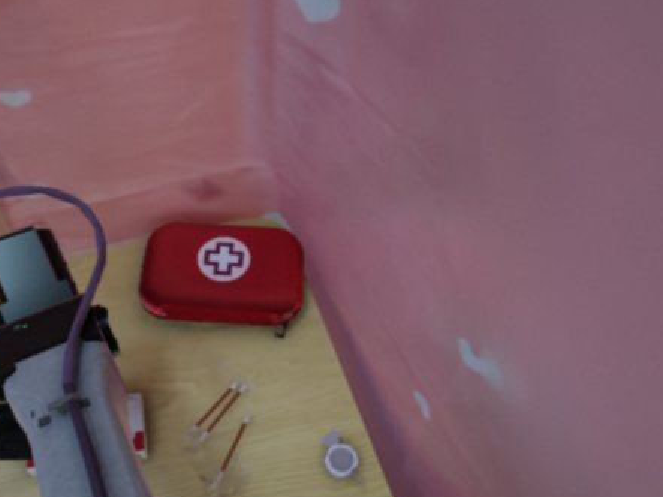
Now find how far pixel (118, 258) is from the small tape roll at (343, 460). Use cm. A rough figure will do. 39 cm
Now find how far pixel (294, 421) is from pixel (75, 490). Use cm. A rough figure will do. 47 cm
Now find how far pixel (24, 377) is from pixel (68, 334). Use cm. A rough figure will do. 4 cm
